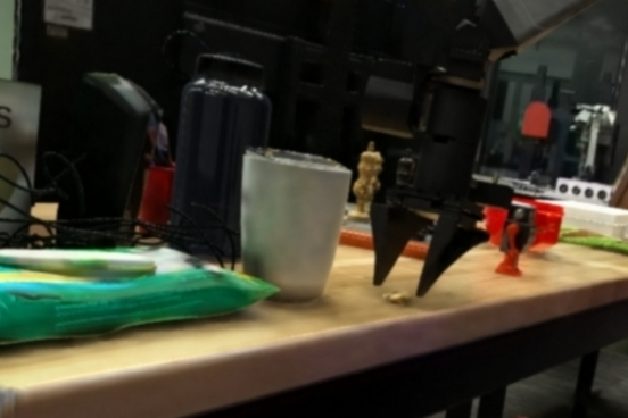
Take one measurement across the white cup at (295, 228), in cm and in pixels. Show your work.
Actual span ≈ 8.6 cm
Opposite edges: (241, 221), (340, 235)
Span in the image = √((340 - 241)² + (235 - 221)²) = 100 px
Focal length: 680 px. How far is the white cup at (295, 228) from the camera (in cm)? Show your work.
Depth = focal length × actual span / span in the image = 680 × 8.6 / 100 = 58.5 cm
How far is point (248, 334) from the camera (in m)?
0.49
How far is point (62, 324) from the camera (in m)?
0.41
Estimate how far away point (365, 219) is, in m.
1.06
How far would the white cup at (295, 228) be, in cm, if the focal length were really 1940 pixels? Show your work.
Depth = focal length × actual span / span in the image = 1940 × 8.6 / 100 = 166.8 cm
